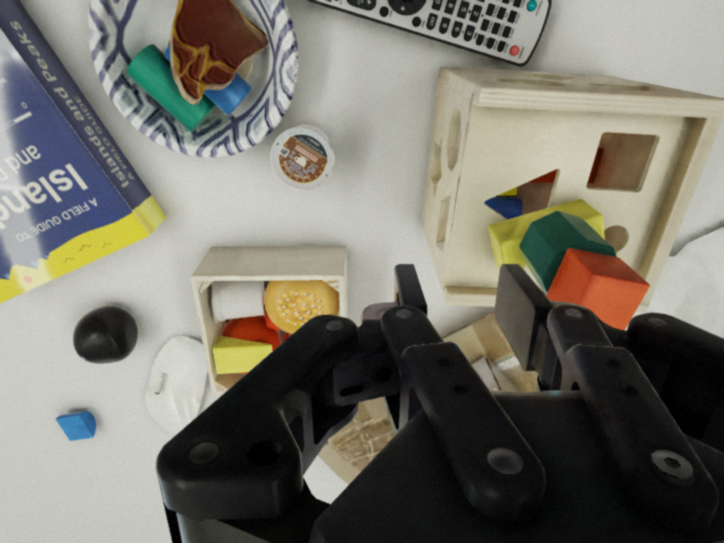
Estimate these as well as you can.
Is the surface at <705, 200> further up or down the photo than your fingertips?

In the photo, the surface at <705, 200> appears further up.

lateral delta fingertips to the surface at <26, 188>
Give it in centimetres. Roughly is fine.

Around 30 centimetres left.

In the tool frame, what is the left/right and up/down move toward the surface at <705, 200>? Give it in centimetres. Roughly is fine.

Shift 29 centimetres right and 3 centimetres down.

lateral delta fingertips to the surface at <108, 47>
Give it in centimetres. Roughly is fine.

Around 22 centimetres left.

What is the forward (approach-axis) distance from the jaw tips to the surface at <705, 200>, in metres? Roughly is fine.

0.27 metres from the fingertips.

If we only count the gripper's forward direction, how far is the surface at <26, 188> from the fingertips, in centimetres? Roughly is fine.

Still 22 centimetres.

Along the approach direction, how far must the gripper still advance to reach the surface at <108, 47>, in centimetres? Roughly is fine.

Roughly 22 centimetres ahead of the tips.

